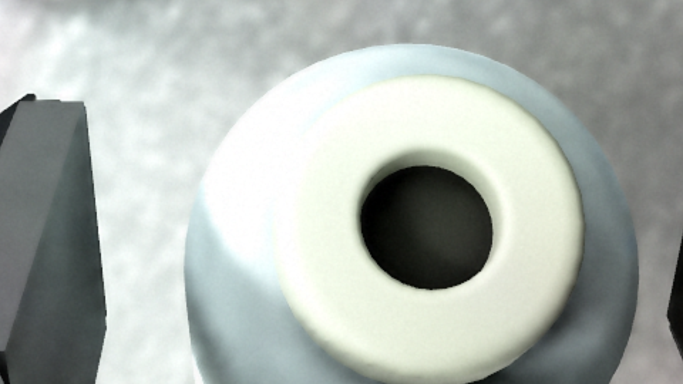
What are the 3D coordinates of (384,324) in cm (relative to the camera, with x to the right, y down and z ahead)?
(0.3, 1.0, 9.0)

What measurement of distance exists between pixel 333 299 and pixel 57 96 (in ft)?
0.39

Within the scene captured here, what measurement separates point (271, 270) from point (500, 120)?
0.02 m

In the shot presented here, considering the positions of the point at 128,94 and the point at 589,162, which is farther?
the point at 128,94

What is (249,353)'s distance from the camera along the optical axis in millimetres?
100

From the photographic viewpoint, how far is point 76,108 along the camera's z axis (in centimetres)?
11.2

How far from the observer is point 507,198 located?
93 millimetres

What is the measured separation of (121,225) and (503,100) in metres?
0.11

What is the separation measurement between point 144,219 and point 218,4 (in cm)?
3.9

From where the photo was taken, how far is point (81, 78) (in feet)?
0.65

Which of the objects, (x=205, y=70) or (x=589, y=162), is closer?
(x=589, y=162)

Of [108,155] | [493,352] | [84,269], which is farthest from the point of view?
[108,155]

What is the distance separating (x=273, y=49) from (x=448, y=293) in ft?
0.38

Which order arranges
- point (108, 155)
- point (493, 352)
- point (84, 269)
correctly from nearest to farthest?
point (493, 352), point (84, 269), point (108, 155)

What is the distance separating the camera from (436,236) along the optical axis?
0.319ft

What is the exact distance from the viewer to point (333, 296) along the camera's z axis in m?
0.09

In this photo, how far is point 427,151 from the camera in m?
0.10

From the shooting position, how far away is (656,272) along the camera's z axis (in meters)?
0.20

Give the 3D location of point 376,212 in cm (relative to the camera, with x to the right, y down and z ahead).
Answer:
(0.3, 0.2, 9.8)

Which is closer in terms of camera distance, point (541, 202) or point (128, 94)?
point (541, 202)

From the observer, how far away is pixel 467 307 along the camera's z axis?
9.1 cm

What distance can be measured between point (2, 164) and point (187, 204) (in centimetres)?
9.2

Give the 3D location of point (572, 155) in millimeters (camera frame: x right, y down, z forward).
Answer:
(19, -3, 103)
